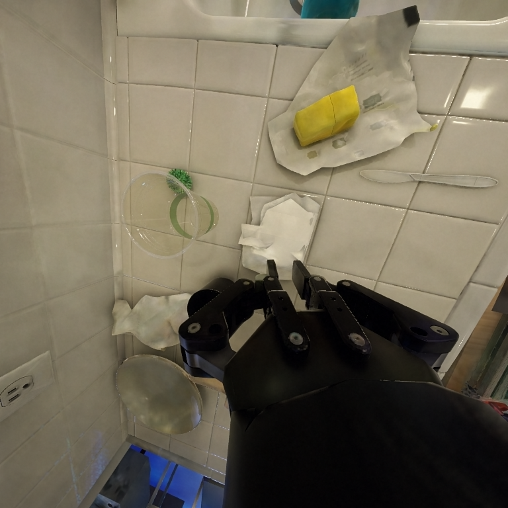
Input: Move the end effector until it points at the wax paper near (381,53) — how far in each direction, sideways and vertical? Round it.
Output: right 0.12 m, up 0.22 m
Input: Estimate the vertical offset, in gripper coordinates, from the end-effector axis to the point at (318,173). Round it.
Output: up 0.10 m
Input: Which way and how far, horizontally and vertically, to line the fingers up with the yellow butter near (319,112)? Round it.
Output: right 0.05 m, up 0.16 m
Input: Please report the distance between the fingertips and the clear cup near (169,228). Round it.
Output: 0.18 m
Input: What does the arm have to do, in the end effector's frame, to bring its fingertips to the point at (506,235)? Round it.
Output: right 0.30 m, up 0.02 m, forward 0.06 m
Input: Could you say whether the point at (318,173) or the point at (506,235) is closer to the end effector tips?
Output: the point at (318,173)
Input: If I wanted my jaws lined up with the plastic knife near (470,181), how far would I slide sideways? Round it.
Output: right 0.24 m
